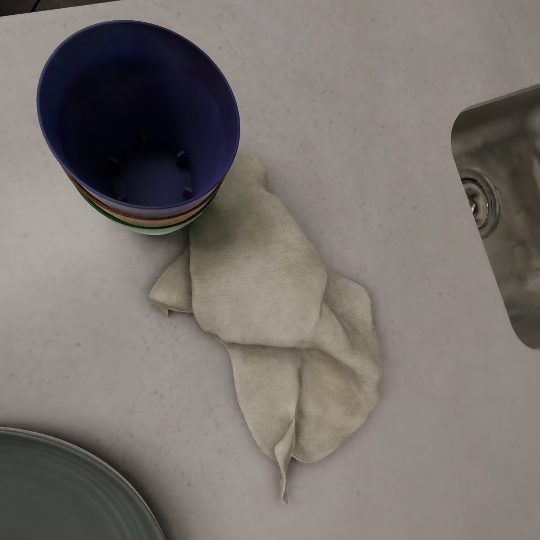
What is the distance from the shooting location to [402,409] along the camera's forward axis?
28.7 cm

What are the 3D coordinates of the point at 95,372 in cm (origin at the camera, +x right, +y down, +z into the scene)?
(-12.1, 7.1, 21.3)

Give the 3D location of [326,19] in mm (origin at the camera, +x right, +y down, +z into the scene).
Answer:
(49, -220, 301)

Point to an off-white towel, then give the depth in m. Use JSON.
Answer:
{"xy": [263, 281], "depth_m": 0.214}

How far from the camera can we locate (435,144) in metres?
0.327

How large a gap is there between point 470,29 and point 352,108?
0.573ft

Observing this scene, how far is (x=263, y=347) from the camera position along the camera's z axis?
9.78 inches

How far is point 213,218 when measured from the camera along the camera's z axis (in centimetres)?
22.6

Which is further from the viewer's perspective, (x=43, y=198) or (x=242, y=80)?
(x=242, y=80)

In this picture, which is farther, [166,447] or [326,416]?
[326,416]

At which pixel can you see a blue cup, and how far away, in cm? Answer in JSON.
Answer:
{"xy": [99, 100], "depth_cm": 15.7}

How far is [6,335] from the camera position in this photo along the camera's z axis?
7.82 inches

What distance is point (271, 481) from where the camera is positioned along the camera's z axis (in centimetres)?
24.3

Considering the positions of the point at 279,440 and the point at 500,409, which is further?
the point at 500,409

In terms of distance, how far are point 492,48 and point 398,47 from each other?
0.119 metres

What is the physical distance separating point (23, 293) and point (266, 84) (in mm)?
243

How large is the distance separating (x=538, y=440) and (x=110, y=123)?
1.540 ft

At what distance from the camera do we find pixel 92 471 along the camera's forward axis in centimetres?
19.3

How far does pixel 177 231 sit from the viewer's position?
240mm
